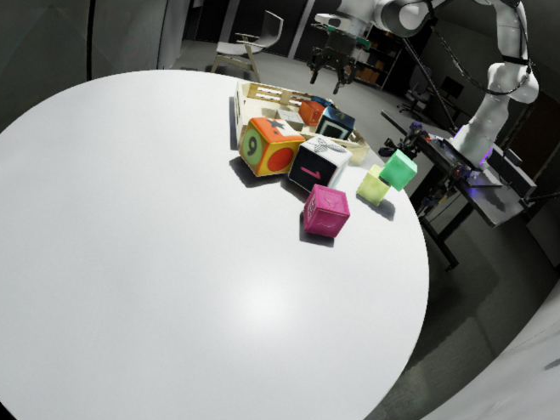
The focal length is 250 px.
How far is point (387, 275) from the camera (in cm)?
36.7
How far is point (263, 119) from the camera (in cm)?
42.1
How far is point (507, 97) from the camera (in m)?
0.633
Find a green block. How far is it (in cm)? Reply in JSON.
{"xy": [399, 178], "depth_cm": 46.2}
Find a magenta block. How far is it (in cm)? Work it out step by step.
Pixel: (332, 215)
Opposite edges: (320, 234), (333, 188)
Span in the image = sqrt((333 - 320)**2 + (234 - 188)**2) = 48 px
Real span ~ 7.4 cm
Depth = focal length * real span / span in the image = 250 * 7.4 / 48 = 38.5 cm
